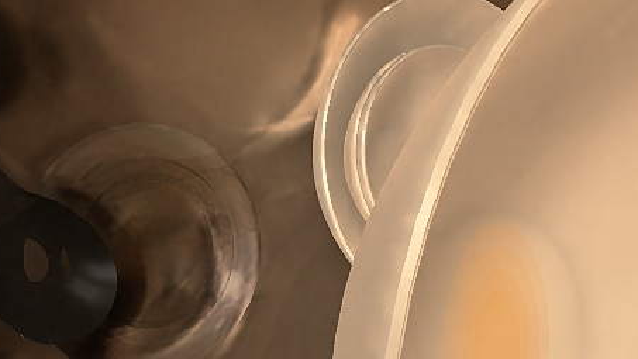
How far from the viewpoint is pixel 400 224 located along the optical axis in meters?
0.109

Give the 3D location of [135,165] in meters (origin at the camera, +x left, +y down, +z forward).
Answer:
(0.077, -0.006, 0.403)

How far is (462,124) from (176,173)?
1.024ft

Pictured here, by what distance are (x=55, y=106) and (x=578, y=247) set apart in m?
0.245

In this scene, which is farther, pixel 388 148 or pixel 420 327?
pixel 388 148

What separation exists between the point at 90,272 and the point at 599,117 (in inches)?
9.80

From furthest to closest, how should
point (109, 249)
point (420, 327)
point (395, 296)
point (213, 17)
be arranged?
1. point (213, 17)
2. point (109, 249)
3. point (420, 327)
4. point (395, 296)

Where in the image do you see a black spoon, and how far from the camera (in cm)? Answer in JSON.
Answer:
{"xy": [65, 318], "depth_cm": 37.9}

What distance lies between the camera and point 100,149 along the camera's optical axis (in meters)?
0.396

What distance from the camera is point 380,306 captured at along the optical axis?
0.107 meters

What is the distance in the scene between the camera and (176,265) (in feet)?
1.360

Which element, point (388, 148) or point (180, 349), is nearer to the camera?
point (180, 349)

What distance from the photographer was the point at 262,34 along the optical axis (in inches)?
17.43

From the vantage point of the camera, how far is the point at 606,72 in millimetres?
184

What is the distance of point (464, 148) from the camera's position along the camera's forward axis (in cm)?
17.6

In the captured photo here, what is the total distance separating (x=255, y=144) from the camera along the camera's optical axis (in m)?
0.438

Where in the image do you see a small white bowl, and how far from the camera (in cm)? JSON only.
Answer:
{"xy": [361, 202], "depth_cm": 40.3}

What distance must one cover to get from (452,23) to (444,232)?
26.5cm

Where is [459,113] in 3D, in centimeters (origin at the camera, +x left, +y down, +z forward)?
(-1.6, -0.8, 11.1)
